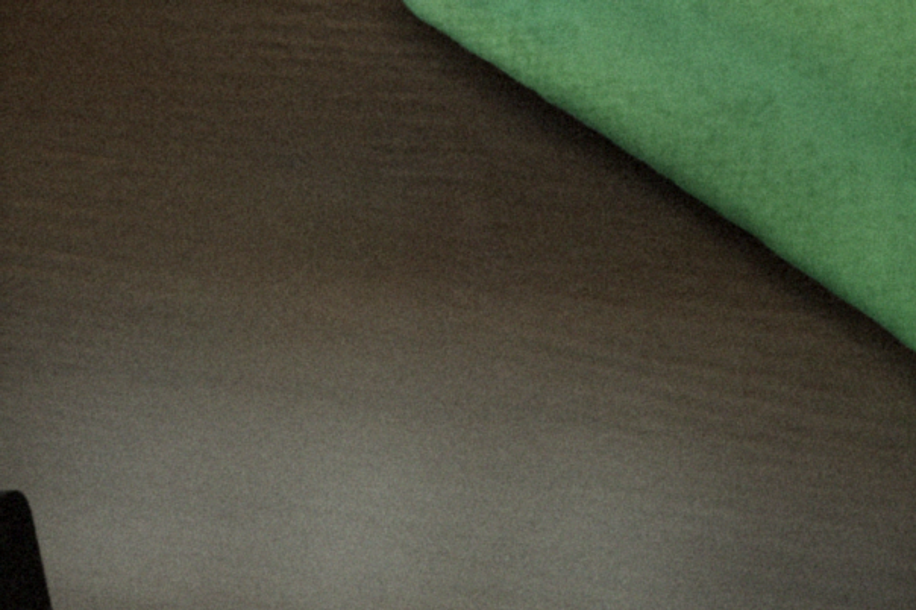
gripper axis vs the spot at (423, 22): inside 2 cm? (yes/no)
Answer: no
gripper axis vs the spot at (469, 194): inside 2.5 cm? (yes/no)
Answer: yes
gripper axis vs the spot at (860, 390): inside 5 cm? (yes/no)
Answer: no
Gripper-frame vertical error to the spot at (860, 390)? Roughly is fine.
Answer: Go 1 in down.
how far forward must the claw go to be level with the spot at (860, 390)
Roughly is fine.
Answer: The spot at (860, 390): 3 in.
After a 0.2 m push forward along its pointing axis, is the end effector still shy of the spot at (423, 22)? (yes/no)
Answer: no
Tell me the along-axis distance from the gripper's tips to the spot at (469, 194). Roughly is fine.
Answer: That'd be 4 in.
